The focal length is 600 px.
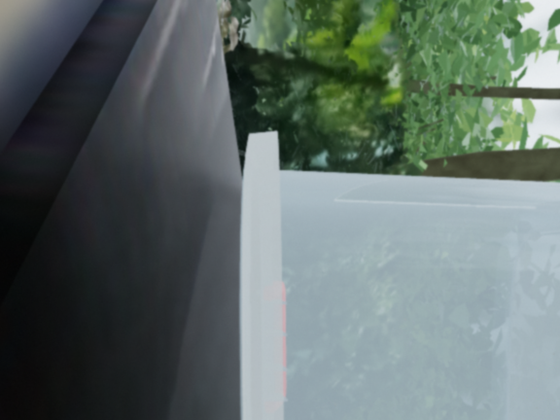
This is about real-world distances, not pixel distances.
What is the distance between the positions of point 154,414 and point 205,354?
0.071 meters

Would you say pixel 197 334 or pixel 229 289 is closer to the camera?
pixel 197 334

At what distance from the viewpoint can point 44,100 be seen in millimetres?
173

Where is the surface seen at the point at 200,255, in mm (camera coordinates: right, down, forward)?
(-34, 20, 261)

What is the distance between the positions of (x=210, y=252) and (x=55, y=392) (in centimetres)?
15.3

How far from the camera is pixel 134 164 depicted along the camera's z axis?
0.617 feet

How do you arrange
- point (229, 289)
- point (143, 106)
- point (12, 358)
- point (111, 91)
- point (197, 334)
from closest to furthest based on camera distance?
point (12, 358) → point (111, 91) → point (143, 106) → point (197, 334) → point (229, 289)

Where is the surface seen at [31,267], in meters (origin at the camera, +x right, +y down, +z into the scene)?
(-0.050, 0.012, 0.124)

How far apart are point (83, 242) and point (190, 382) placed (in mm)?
103

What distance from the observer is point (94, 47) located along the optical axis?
0.646ft

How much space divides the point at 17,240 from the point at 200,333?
13.6cm

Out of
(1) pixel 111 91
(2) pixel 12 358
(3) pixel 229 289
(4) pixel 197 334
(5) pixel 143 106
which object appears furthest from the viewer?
(3) pixel 229 289

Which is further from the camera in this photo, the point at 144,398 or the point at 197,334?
the point at 197,334

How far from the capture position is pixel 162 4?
229 millimetres

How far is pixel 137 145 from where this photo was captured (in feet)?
0.629

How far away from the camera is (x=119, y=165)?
0.575 feet

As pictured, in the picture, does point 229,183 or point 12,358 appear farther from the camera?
point 229,183

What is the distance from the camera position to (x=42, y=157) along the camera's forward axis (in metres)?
0.150

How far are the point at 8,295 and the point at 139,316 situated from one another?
70 millimetres

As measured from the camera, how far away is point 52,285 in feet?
0.433

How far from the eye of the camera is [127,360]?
6.70 inches

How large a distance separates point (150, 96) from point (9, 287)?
0.105 metres

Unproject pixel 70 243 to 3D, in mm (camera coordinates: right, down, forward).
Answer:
(-48, 8, 142)
